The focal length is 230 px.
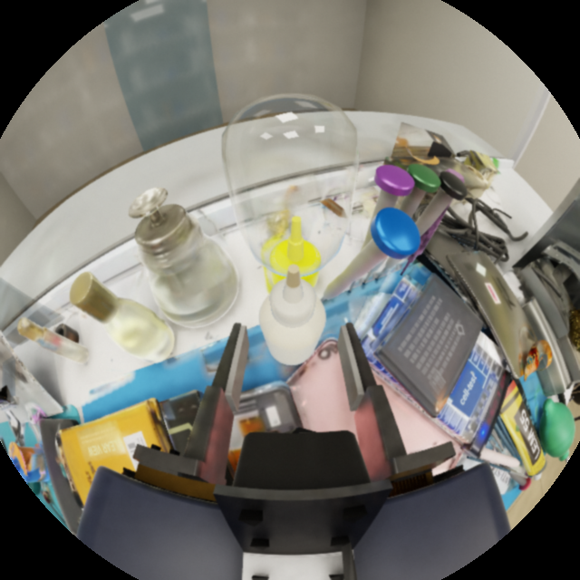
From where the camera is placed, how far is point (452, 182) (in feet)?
0.275

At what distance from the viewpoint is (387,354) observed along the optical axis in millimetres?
139

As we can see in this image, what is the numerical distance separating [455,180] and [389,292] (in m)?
0.119

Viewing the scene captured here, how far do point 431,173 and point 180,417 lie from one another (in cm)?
19.9

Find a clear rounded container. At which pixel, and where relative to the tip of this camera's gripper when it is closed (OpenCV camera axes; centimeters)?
(292,161), offset (-0.1, -7.8, -5.6)

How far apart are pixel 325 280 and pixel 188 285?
0.115m

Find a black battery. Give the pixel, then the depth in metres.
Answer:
[423, 343], 0.141 metres

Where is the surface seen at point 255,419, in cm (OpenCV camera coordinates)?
(-2.2, 8.2, 12.6)

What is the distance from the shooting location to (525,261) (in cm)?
18.6

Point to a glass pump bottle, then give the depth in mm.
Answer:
(214, 285), 152 mm

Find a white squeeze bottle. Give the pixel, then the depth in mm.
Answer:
(302,338), 108 mm

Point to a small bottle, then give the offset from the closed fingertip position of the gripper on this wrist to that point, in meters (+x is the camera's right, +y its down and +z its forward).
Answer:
[72,353], offset (-0.204, 0.031, -0.002)

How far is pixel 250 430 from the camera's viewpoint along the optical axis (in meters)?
0.122

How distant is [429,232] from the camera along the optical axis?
14.5cm

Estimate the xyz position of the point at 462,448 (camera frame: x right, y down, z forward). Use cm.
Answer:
(13.7, 12.6, 10.9)

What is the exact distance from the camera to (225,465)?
0.249ft

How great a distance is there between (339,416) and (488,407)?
5.13 inches

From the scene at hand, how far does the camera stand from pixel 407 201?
10.1 cm

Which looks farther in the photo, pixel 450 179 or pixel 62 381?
pixel 62 381

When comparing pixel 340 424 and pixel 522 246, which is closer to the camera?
pixel 340 424

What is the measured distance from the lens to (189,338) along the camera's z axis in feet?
0.562

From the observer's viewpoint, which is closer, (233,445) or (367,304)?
(233,445)
